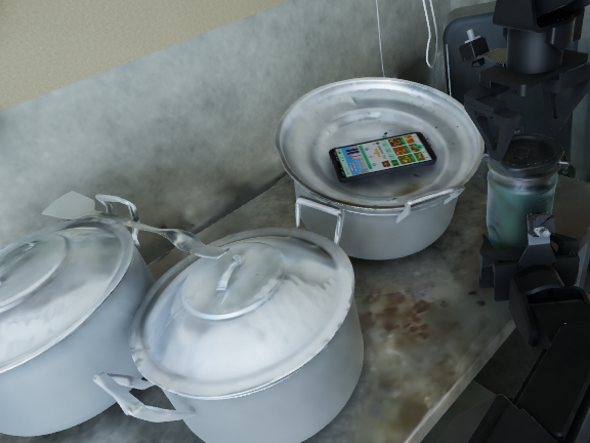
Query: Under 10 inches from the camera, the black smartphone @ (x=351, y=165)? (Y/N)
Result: N.
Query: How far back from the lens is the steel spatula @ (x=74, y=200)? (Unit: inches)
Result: That's 29.2 inches.
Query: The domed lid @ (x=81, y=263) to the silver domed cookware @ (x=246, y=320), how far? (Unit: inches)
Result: Roughly 9.2 inches.
